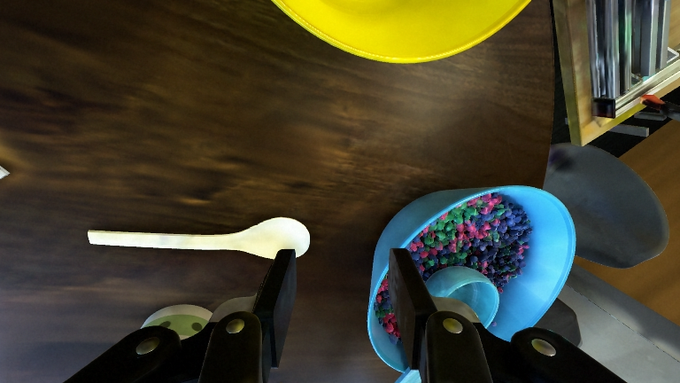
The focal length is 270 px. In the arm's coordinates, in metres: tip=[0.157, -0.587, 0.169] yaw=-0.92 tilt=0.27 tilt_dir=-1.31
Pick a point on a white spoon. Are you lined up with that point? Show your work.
White spoon: pixel (267, 237)
Going straight down, the gripper lands at: (308, 183)
Gap right in the picture ~ -0.033 m
Gap up in the picture ~ -0.040 m
Picture right, in the arm's axes = (cos(yaw), sin(yaw)) = (cos(-0.92), sin(-0.92)) = (0.606, -0.796)
Picture up, in the arm's axes = (-sin(yaw), cos(yaw)) = (0.796, 0.606)
Move = gap right * picture right + gap up * picture up = -0.033 * (0.606, -0.796) + (-0.040) * (0.796, 0.606) = (-0.052, 0.002) m
New position = tip + move = (0.157, -0.587) + (-0.052, 0.002) = (0.105, -0.585) m
Distance to move = sqrt((-0.052)**2 + 0.002**2) = 0.052 m
Lined up (within 0.02 m)? 0.052 >= 0.02, so no
